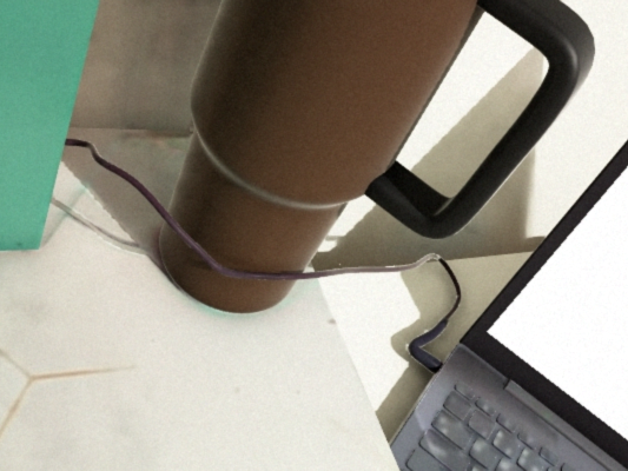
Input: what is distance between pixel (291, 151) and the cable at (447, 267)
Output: Close to 322 mm.
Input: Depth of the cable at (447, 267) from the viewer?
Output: It's about 699 mm away.
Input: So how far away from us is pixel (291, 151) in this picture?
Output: Around 400 mm.
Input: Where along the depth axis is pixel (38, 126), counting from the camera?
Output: Pixel (38, 126) sits about 428 mm away.
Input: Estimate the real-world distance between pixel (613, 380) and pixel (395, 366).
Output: roughly 137 mm
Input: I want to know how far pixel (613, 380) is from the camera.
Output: I'd say 614 mm.
